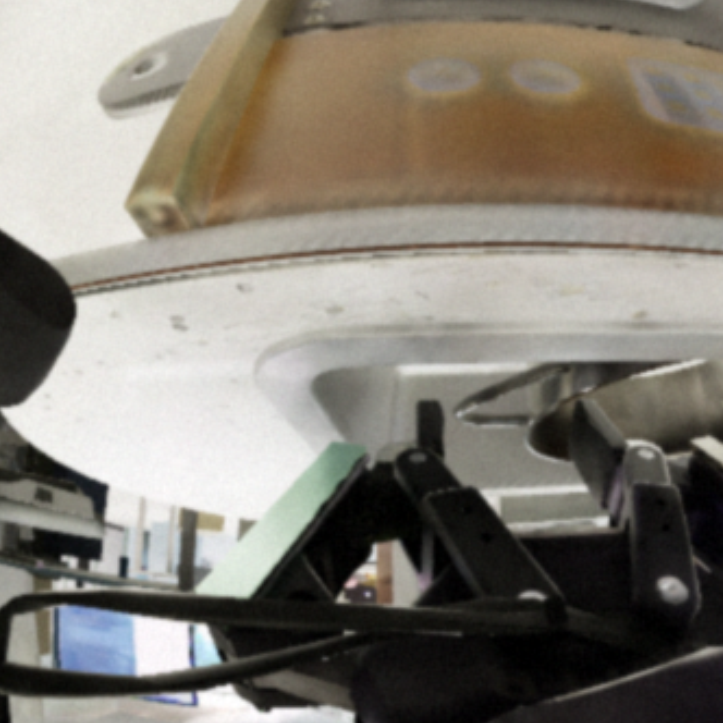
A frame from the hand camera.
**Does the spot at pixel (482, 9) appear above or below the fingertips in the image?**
above

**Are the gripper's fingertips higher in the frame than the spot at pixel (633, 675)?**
yes

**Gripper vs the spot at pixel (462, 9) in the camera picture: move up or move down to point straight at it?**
up

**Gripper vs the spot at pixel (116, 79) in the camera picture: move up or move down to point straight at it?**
up

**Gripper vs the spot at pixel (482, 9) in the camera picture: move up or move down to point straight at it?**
up

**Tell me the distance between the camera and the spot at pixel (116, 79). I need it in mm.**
156mm

